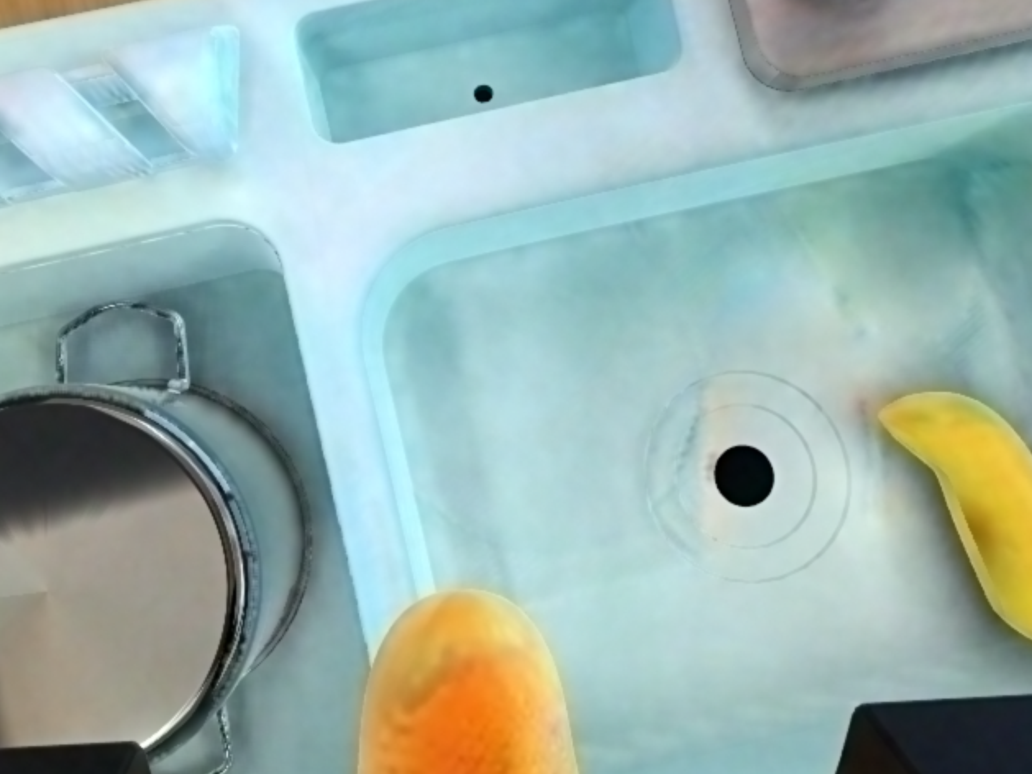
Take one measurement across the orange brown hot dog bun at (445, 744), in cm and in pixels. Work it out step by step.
Physical span ~ 3.2 cm
Endpoints: (359, 750), (570, 737)
Apparent span = sqrt((570 - 359)**2 + (750 - 737)**2) = 211 px
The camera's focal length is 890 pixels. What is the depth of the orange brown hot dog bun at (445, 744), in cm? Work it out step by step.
Distance from the camera = focal length * physical span / apparent span = 890 * 3.2 / 211 = 13.5 cm
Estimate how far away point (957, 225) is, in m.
0.274
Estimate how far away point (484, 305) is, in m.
0.269
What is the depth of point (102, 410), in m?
0.194
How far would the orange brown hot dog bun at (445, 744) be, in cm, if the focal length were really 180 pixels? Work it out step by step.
Distance from the camera = focal length * physical span / apparent span = 180 * 3.2 / 211 = 2.7 cm
